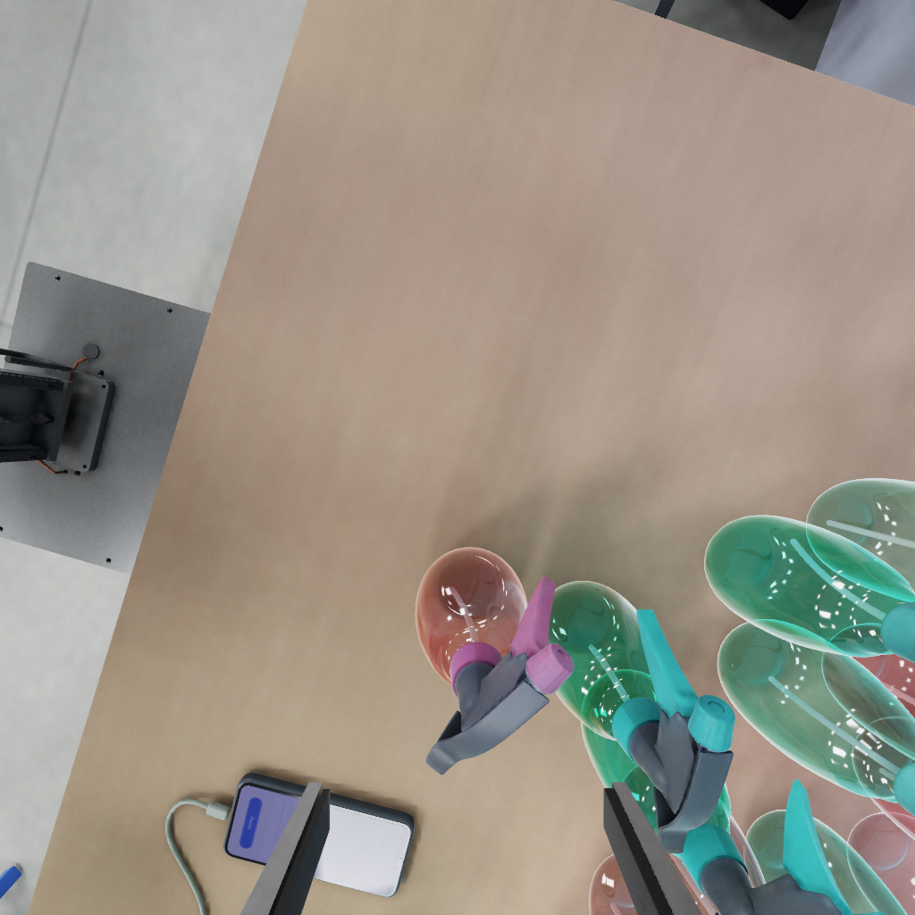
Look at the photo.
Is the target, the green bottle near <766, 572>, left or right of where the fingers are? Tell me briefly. Right, as far as I can tell.
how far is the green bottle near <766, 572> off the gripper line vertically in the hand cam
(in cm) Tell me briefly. Around 2.6 cm up, I think.
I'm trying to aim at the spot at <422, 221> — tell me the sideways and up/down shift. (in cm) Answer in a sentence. Jog 3.2 cm left and 29.9 cm up.
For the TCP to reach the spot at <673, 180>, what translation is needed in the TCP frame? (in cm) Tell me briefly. Looks like 17.5 cm right, 33.0 cm up and 22.1 cm forward.
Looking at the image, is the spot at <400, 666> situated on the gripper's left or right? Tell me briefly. Left for the spot at <400, 666>.
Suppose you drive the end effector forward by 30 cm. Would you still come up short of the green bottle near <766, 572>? nope
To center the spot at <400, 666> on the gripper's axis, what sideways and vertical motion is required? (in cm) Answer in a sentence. The sideways and vertical offset from the gripper's axis to the spot at <400, 666> is 5.3 cm left and 8.3 cm down.
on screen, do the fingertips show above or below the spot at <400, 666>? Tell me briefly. In the photo, the fingertips are below the spot at <400, 666>.
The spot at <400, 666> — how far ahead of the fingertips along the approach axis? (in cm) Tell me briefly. The spot at <400, 666>: 24.1 cm.
